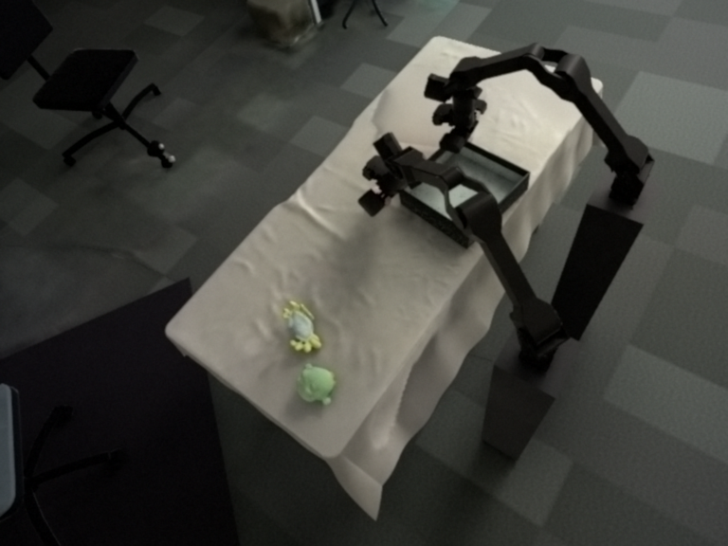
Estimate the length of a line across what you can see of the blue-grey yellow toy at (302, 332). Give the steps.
Physical span: about 13.5 cm
Edges: (293, 301), (308, 352)
Apparent span = sqrt((308 - 293)^2 + (352 - 301)^2) = 53 px
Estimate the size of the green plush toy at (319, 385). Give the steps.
Physical span: about 8.6 cm
Edges: (297, 379), (333, 389)
Apparent span = sqrt((333 - 297)^2 + (389 - 379)^2) = 37 px
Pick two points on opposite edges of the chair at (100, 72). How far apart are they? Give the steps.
Physical span: about 53.8 cm
Edges: (50, 109), (132, 49)
Apparent span = sqrt((132 - 50)^2 + (109 - 49)^2) = 102 px
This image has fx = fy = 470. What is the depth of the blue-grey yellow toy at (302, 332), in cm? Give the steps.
Depth = focal length * physical span / apparent span = 470 * 13.5 / 53 = 119.7 cm
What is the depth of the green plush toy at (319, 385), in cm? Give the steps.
Depth = focal length * physical span / apparent span = 470 * 8.6 / 37 = 109.2 cm
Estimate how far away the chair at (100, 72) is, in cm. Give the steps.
Depth = focal length * physical span / apparent span = 470 * 53.8 / 102 = 247.9 cm
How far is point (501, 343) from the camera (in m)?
1.87
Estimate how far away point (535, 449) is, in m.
1.65
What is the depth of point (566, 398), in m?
1.72
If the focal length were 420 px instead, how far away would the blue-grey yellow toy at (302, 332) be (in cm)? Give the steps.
Depth = focal length * physical span / apparent span = 420 * 13.5 / 53 = 107.0 cm
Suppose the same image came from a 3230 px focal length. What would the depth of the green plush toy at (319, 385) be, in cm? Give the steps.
Depth = focal length * physical span / apparent span = 3230 * 8.6 / 37 = 750.8 cm
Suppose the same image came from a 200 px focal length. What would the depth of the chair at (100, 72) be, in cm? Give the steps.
Depth = focal length * physical span / apparent span = 200 * 53.8 / 102 = 105.5 cm
